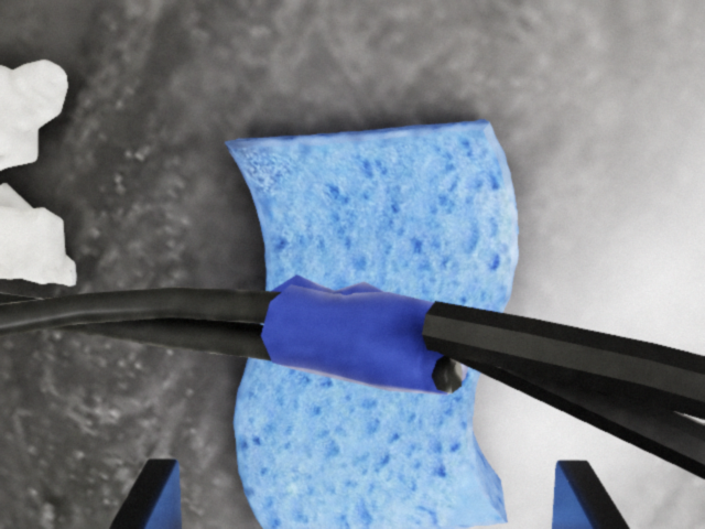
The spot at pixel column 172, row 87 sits twenty-one centimetres from the camera.
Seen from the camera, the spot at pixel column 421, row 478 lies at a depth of twenty-one centimetres.
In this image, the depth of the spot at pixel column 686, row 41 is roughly twenty-one centimetres.
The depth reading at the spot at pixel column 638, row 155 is twenty-two centimetres.
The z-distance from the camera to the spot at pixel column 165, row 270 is twenty-two centimetres.
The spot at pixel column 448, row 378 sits seven centimetres from the camera.
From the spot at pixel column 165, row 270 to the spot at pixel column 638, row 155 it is fourteen centimetres.
